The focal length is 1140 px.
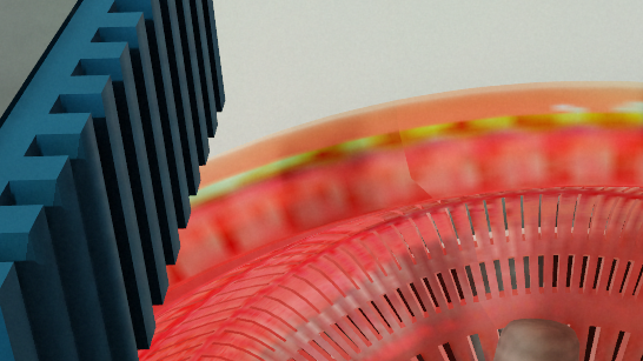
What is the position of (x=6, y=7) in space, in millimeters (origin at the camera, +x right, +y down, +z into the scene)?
(-17, -10, 66)

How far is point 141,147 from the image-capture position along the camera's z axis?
2.53 inches

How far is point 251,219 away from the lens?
0.452 feet

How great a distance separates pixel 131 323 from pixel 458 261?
16.1cm

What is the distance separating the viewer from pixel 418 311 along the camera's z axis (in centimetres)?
22.4

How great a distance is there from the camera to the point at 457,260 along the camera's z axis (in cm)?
21.8

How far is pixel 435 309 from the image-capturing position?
0.734 feet

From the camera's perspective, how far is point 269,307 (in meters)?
0.220

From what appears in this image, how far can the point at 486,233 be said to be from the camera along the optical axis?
214mm

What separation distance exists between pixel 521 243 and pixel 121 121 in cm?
16.1

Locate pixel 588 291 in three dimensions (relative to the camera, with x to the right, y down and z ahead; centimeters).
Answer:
(5.2, 2.2, 21.9)

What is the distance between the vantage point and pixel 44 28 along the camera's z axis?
0.063 m

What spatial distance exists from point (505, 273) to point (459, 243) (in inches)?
0.46

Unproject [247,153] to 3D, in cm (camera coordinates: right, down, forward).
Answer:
(-0.9, -0.3, 13.7)

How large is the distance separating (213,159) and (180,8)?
6.5 centimetres

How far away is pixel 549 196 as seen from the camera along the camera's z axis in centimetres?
20.5

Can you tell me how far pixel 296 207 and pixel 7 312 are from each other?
9.3 centimetres
